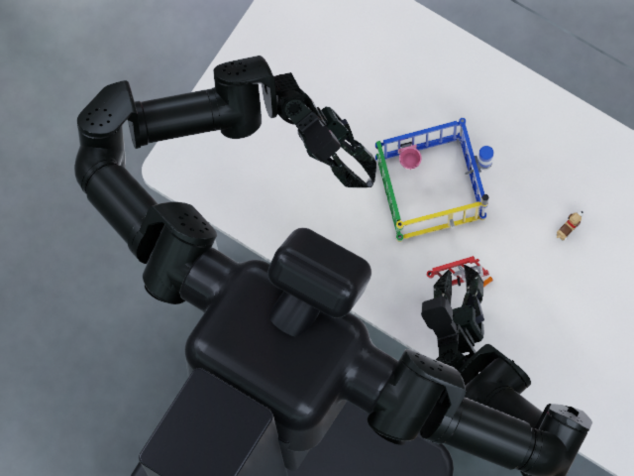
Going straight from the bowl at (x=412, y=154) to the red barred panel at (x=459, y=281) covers 0.3 m.
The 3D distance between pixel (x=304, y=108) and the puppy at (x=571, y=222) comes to 0.7 m.
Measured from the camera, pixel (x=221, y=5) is 5.7 m away.
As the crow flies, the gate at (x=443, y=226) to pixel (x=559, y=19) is 1.1 m.
